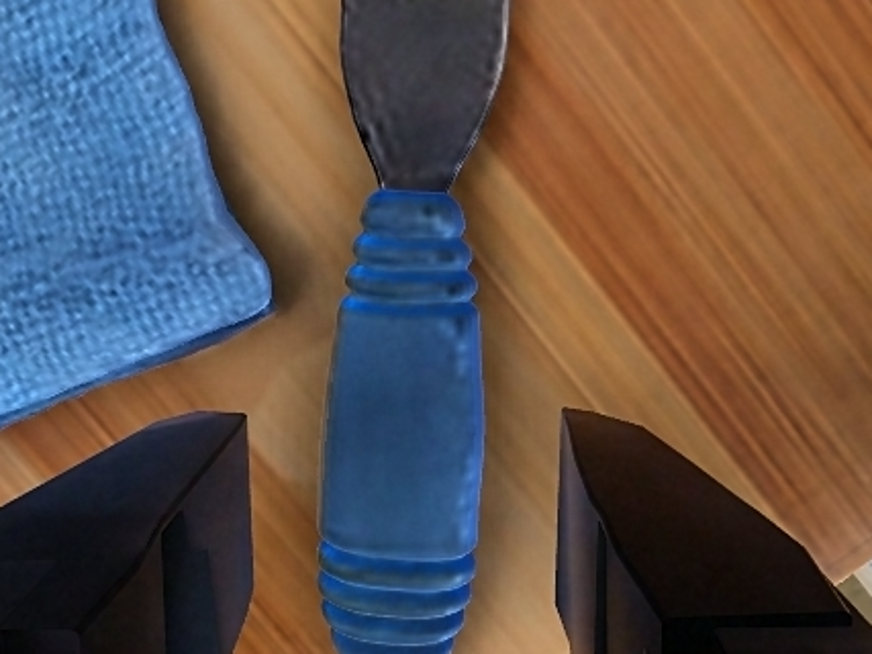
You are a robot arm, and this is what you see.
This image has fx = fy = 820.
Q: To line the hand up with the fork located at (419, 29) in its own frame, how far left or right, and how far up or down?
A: 0.1 centimetres right / 6.0 centimetres up.
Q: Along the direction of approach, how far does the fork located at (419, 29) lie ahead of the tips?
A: Around 2.9 centimetres.
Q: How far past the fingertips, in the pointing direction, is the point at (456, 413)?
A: Around 1.8 centimetres.
